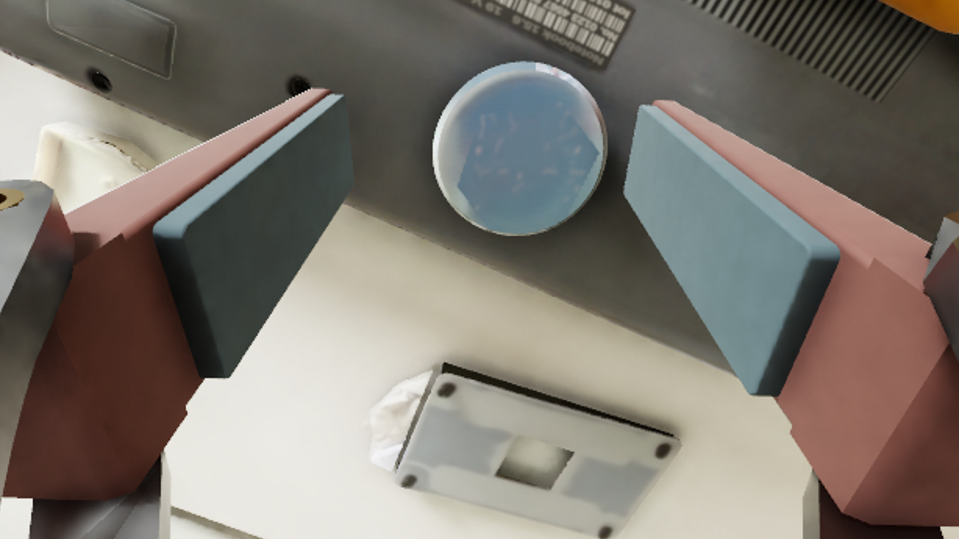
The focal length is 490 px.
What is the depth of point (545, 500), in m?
0.210
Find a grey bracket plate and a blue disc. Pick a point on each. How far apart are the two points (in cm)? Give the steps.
Grey bracket plate: at (475, 408), depth: about 19.0 cm
Blue disc: at (536, 135), depth: about 11.7 cm
Offset across the image: about 9.3 cm
Depth offset = 19.0 - 11.7 = 7.3 cm
Distance = sqrt(offset across the image^2 + depth offset^2) = sqrt(9.3^2 + 7.3^2) = 11.8 cm
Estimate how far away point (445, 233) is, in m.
0.143
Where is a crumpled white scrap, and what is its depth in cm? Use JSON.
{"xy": [381, 452], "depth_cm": 20.5}
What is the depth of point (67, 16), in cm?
12.0
